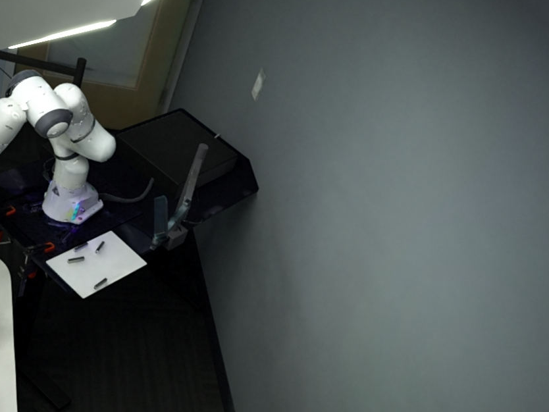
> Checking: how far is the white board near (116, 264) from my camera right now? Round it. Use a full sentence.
From the lens, the white board near (116, 264) is about 2.6 m away.
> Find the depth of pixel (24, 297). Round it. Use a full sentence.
The estimated depth of pixel (24, 297) from the camera is 2.9 m.
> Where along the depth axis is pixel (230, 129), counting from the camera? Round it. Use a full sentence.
Pixel (230, 129) has a depth from the camera of 3.7 m.
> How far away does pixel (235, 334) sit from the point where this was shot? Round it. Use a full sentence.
As far as I can tell, pixel (235, 334) is 3.3 m from the camera.
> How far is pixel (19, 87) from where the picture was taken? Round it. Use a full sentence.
Looking through the camera, pixel (19, 87) is about 2.1 m away.
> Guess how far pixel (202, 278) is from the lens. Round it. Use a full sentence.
The depth of pixel (202, 278) is 3.8 m.
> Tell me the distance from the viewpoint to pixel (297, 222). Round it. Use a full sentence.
The scene depth at pixel (297, 222) is 2.9 m.
